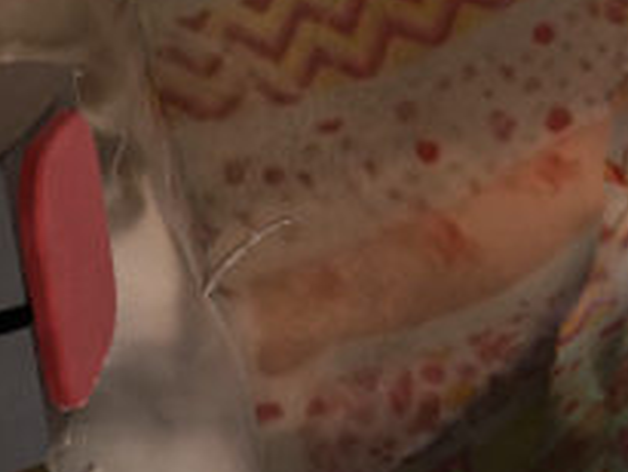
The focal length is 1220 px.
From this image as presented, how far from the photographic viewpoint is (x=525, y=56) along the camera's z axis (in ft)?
1.489

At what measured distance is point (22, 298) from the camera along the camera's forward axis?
14.5 centimetres

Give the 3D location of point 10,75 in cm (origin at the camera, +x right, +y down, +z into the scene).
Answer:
(-4.2, -2.3, 17.4)

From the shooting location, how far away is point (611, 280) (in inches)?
17.51

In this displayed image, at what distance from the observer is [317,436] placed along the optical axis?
441 mm

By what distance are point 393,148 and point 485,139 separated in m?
0.035

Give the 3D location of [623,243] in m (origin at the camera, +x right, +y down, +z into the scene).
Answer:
(0.115, 0.003, 0.445)

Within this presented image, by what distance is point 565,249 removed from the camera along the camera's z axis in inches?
17.32

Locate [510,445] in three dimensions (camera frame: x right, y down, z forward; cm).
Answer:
(7.7, 8.2, 48.3)

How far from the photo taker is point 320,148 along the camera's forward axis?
456mm

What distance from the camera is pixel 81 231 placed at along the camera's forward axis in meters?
0.161

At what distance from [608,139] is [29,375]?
0.347 meters

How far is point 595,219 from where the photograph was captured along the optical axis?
44.4 cm

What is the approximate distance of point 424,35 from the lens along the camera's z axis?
0.448m

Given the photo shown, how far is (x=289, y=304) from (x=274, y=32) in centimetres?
10.0
